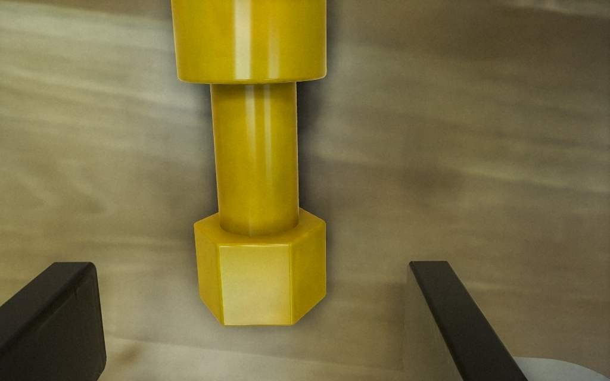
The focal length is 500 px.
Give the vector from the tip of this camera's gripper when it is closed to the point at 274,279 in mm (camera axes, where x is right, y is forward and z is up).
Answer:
(4, 3, 5)

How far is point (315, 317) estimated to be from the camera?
5.02 inches

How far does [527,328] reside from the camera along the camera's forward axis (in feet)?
0.422

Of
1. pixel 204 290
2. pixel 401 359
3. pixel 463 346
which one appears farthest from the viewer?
pixel 401 359

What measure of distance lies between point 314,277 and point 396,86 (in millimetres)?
46

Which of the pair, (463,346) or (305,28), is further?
(305,28)

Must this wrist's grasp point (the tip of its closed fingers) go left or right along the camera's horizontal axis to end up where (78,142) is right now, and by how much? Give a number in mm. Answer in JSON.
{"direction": "left", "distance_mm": 43}

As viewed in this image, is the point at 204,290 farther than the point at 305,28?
Yes

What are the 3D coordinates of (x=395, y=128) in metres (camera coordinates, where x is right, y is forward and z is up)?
(0.021, 0.116, 0.014)

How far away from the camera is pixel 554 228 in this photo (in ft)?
0.400

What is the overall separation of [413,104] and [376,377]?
0.071m

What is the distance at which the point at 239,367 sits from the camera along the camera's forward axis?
0.430 feet

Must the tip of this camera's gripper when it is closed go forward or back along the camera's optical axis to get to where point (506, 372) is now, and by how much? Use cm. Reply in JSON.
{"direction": "back", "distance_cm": 3.9}

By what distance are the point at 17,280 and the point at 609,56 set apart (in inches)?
5.88

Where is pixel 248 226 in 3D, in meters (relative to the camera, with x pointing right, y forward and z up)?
(-0.011, 0.099, -0.007)

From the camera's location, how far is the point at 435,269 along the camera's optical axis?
0.083 meters

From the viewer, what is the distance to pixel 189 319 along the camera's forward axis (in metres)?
0.128

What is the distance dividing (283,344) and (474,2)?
94 millimetres

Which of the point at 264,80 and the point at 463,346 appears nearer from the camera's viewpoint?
the point at 463,346

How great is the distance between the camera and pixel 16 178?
11.9 cm

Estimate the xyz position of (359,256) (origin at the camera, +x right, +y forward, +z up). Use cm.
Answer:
(1.3, 12.4, -1.6)

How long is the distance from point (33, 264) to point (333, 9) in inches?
3.71

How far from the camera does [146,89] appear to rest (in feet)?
0.372

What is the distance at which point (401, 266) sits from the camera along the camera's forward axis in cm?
12.4

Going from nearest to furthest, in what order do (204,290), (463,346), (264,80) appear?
(463,346), (264,80), (204,290)

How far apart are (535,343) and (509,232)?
32 mm

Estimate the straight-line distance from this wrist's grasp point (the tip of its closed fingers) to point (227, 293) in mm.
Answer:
7
